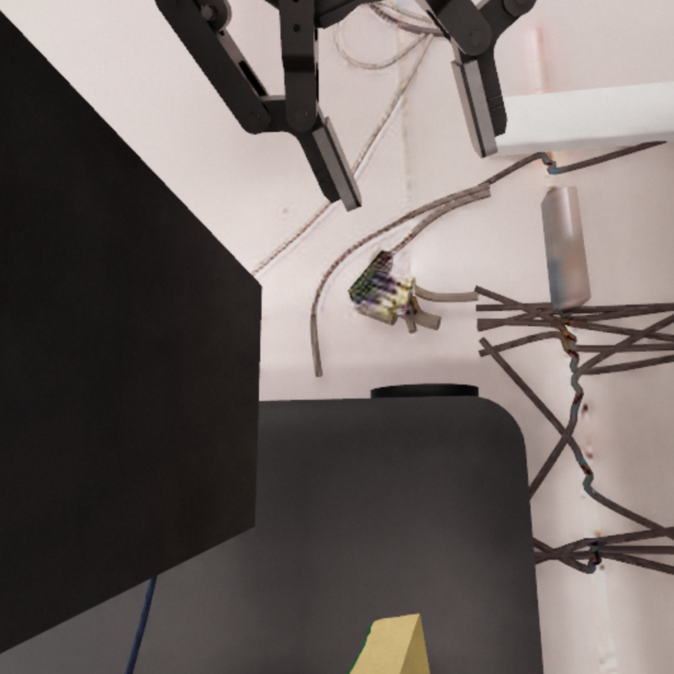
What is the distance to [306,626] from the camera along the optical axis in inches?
18.92

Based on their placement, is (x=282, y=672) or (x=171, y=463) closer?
(x=171, y=463)

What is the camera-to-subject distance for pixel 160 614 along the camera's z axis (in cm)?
50.2

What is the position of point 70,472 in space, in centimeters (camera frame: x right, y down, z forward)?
(-7.0, 3.6, 13.8)

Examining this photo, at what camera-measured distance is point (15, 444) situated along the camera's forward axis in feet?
0.393

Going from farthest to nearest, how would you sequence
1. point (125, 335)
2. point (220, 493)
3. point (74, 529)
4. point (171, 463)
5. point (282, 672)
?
point (282, 672), point (220, 493), point (171, 463), point (125, 335), point (74, 529)

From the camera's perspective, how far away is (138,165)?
7.03 inches

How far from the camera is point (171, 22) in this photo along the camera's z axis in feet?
0.632

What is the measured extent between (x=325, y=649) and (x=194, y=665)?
0.409 feet

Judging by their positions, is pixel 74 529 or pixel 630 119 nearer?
pixel 74 529

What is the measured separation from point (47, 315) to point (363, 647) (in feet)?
0.728

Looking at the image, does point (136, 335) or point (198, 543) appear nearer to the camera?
point (136, 335)

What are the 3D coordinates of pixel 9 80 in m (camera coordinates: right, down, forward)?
(-0.075, -0.059, 0.122)

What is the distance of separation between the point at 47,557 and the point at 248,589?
1.345 ft

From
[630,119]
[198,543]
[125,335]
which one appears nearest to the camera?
[125,335]

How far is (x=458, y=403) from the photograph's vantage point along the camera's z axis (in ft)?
1.646

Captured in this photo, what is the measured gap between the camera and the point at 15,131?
123 mm

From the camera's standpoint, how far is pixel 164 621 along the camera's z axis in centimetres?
50.0

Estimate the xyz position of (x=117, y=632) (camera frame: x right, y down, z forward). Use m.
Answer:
(-0.210, 0.284, 0.504)

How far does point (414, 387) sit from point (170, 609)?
12.50 inches

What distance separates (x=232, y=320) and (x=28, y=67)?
152 mm

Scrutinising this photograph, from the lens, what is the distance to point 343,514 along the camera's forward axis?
0.496 m

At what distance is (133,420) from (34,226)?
0.225 feet
